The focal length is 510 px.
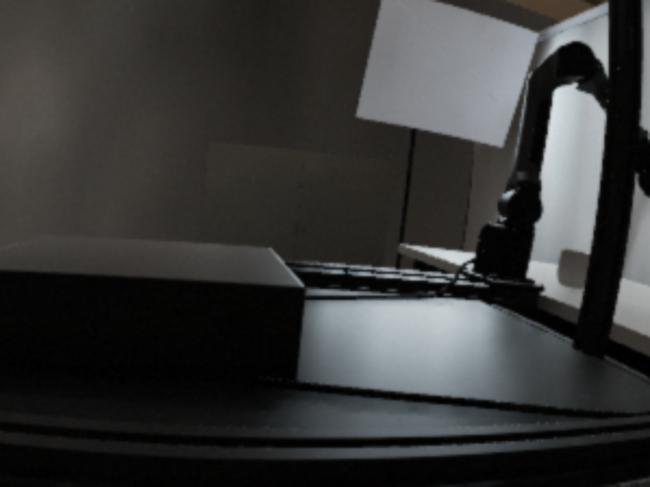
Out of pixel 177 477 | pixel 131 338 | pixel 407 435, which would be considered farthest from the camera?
pixel 131 338

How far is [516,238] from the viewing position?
0.817 meters

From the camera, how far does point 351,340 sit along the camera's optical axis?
476mm

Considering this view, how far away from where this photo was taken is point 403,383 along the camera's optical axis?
0.370 meters

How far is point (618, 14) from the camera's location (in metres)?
0.496

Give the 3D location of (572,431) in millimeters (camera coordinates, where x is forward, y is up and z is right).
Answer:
(249, -102, 142)

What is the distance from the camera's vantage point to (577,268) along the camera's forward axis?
974 millimetres

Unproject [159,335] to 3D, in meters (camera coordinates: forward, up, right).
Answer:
(0.321, -0.060, -0.110)

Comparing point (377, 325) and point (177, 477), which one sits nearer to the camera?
point (177, 477)

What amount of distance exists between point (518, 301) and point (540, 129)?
29.7 cm

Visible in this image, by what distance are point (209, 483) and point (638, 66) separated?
1.945ft

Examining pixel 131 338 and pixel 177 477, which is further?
pixel 131 338

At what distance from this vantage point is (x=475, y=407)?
1.095 feet

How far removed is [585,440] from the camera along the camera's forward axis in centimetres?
23.5

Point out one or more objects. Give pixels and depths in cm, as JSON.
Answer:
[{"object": "black box", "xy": [31, 303], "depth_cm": 29.9}]

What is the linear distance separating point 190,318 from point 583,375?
0.367m

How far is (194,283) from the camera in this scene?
0.322 m

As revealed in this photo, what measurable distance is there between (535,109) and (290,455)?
2.568 ft
